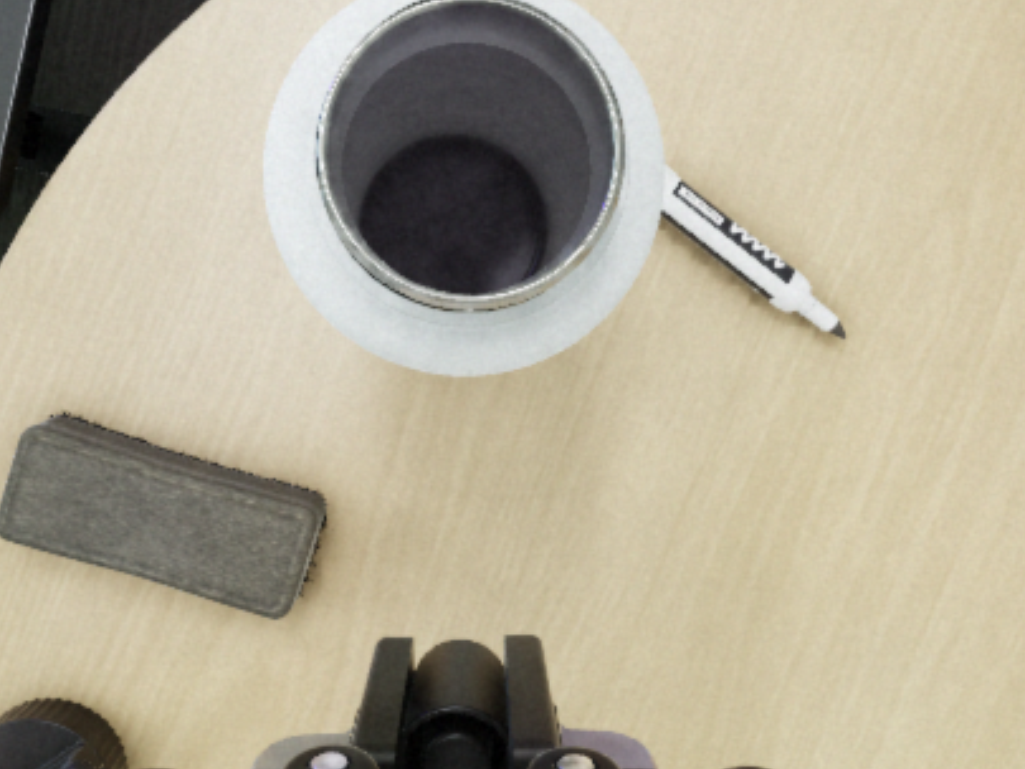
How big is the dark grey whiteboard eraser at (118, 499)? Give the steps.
True size ≈ 12.7 cm
Opposite edges: (10, 468), (310, 556)
Apparent size = √((310 - 10)² + (556 - 468)²) = 313 px
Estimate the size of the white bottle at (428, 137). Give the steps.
True size ≈ 8.6 cm
Opposite edges: (321, 30), (607, 316)
Apparent size = √((607 - 321)² + (316 - 30)²) = 404 px
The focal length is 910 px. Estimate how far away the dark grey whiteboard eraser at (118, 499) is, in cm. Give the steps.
Distance from the camera = focal length × true size / apparent size = 910 × 12.7 / 313 = 36.9 cm
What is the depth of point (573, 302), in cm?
19.5
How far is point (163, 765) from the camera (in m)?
0.410
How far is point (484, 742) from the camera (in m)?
0.131
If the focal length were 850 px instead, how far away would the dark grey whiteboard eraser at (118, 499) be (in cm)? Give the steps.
Distance from the camera = focal length × true size / apparent size = 850 × 12.7 / 313 = 34.5 cm
